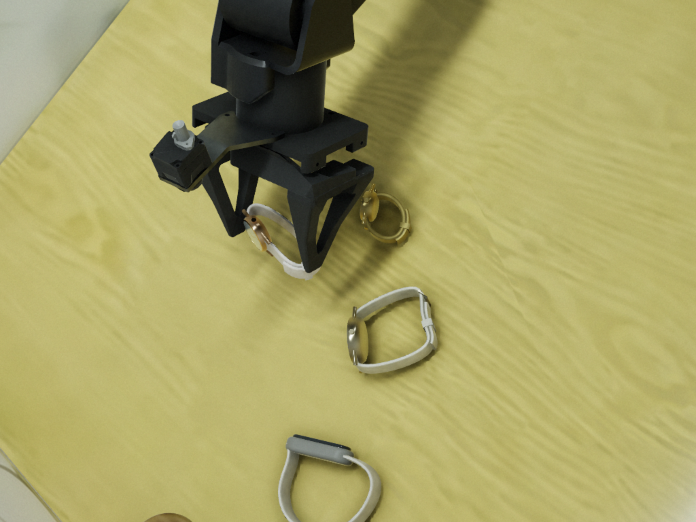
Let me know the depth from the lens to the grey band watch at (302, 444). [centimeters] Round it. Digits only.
86
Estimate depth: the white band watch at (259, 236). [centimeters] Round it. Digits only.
88
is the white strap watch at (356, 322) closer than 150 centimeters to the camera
Yes.
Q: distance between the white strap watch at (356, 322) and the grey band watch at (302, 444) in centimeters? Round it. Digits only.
9
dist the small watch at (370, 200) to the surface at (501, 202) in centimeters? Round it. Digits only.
9
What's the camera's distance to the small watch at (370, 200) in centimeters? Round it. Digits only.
90
